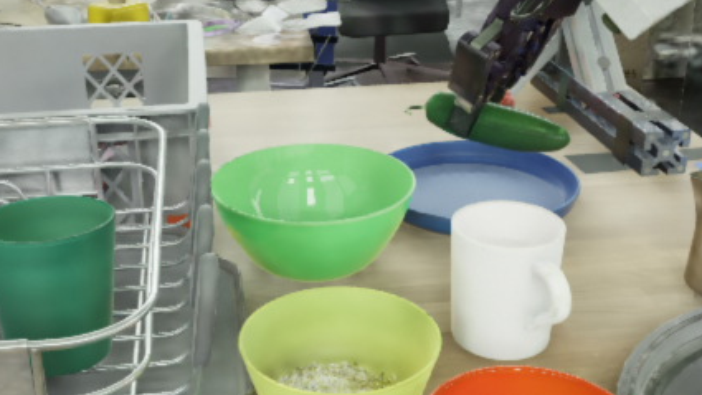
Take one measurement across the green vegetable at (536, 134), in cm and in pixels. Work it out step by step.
Real size ~ 7.8 cm
Edges: (477, 120), (569, 143)
Size in pixels = sqrt((569 - 477)**2 + (143 - 120)**2) = 95 px
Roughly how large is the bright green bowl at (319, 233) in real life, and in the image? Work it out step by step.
Real size ~ 13.7 cm
Edges: (218, 213), (405, 213)
Size in pixels = 405 - 218 = 187 px
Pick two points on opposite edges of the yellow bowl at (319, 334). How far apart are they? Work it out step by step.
Real size ~ 10.6 cm
Edges: (244, 365), (434, 365)
Size in pixels = 434 - 244 = 190 px
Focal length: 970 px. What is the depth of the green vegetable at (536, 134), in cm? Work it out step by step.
Depth = focal length * real size / size in pixels = 970 * 7.8 / 95 = 79.6 cm
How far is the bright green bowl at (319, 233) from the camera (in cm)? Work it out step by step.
Depth = focal length * real size / size in pixels = 970 * 13.7 / 187 = 71.1 cm
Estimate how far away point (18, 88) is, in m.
1.00
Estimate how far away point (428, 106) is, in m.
0.82
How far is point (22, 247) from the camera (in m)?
0.49
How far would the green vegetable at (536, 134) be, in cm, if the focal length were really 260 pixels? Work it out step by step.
Depth = focal length * real size / size in pixels = 260 * 7.8 / 95 = 21.3 cm
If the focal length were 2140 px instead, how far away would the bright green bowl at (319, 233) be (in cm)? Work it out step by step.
Depth = focal length * real size / size in pixels = 2140 * 13.7 / 187 = 156.8 cm
